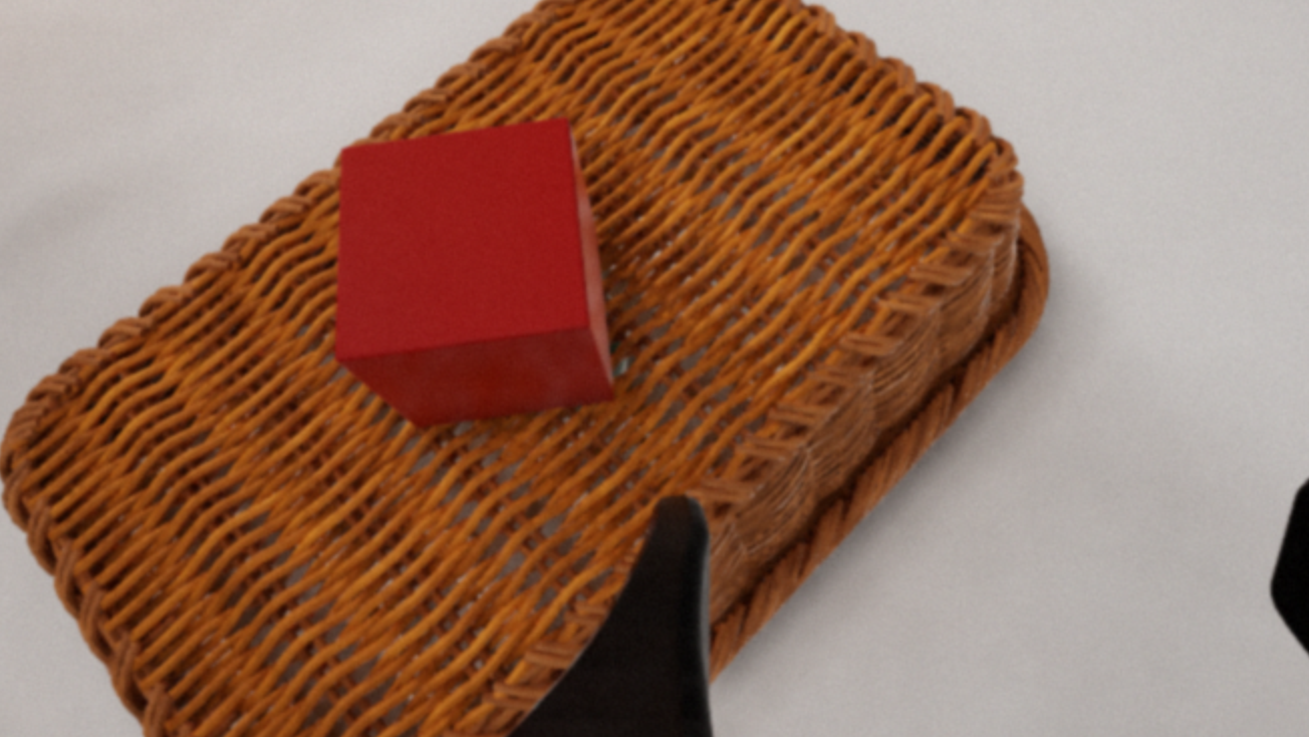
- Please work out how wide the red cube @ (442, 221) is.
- around 5.1 centimeters
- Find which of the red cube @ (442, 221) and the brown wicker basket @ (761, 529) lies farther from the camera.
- the brown wicker basket
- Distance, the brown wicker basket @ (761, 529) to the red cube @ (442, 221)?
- around 11.0 centimeters
